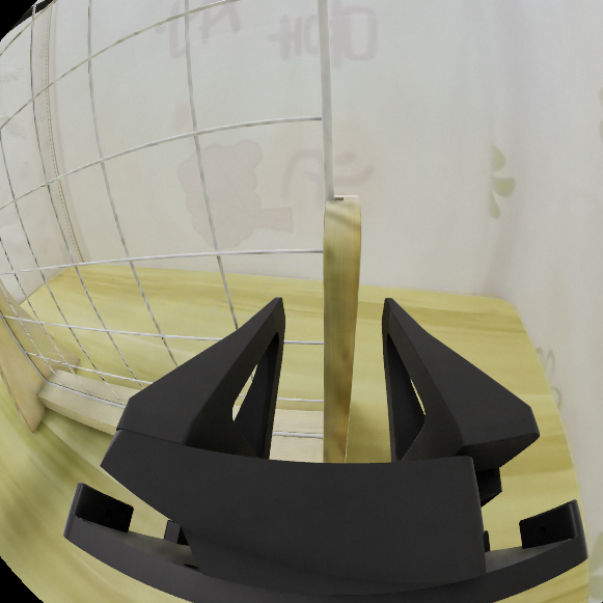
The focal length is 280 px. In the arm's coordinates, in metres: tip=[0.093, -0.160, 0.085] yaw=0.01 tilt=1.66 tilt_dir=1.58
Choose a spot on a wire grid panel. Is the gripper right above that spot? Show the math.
Wire grid panel: at (328, 144)
Where the gripper would land: (333, 459)
Gap right in the picture ≈ -0.001 m
Gap up in the picture ≈ 0.004 m
Picture right, in the arm's axes = (cos(yaw), sin(yaw)) = (cos(0.01), sin(0.01)) = (1.000, 0.010)
Picture up, in the arm's axes = (-sin(yaw), cos(yaw)) = (-0.010, 1.000)
Move = gap right × picture right + gap up × picture up = -0.001 × (1.000, 0.010) + 0.004 × (-0.010, 1.000) = (-0.001, 0.004) m
Target = tip + move = (0.093, -0.160) + (-0.001, 0.004) = (0.092, -0.156) m
Distance to move = √((-0.001)² + 0.004²) = 0.004 m
Lined up (within 0.02 m)? 0.004 < 0.02, so yes
